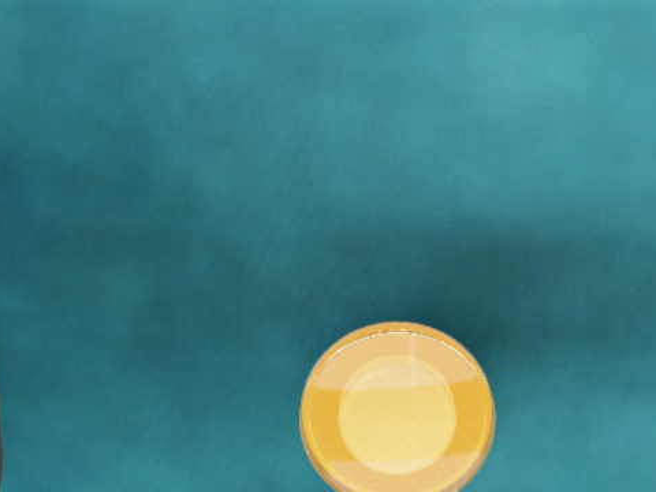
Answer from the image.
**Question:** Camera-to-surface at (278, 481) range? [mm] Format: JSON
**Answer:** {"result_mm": 150}

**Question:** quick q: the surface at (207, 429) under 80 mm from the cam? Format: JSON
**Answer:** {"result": false}

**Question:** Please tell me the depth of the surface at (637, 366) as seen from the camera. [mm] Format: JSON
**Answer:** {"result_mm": 143}

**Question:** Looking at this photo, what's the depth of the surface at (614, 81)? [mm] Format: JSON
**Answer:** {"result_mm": 134}

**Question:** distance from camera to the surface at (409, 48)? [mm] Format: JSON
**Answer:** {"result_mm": 134}

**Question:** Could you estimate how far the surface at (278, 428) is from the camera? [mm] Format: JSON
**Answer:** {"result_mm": 148}

